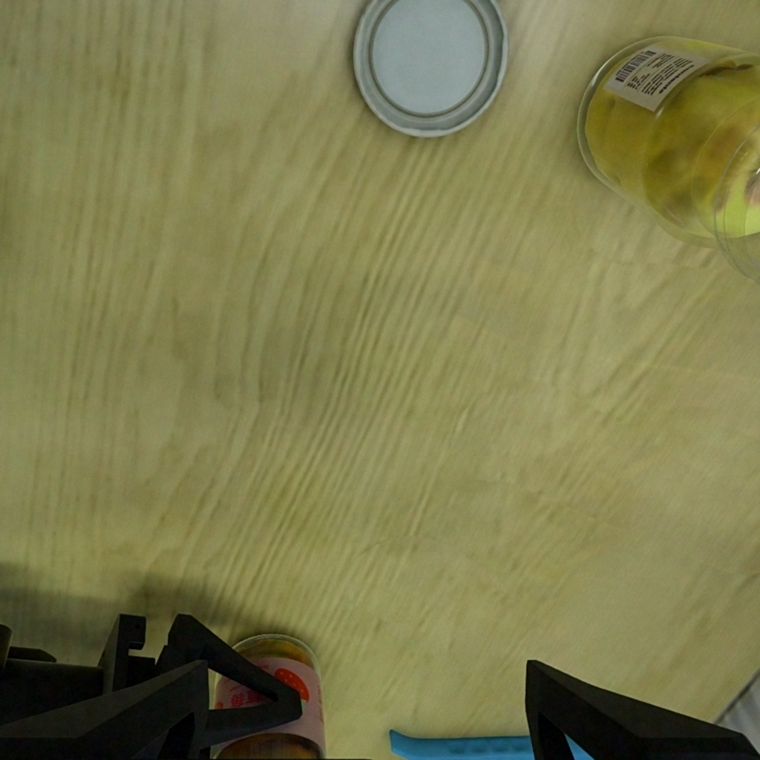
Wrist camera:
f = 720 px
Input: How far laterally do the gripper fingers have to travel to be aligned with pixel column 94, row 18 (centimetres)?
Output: Left 10.0 centimetres
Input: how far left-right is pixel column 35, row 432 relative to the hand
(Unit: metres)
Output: Left 0.163 metres
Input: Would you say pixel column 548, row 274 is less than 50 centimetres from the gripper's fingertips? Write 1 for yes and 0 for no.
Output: 1
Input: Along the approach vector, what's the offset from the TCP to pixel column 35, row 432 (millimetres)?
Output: 165 millimetres
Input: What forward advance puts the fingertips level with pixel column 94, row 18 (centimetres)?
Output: 10.7 centimetres
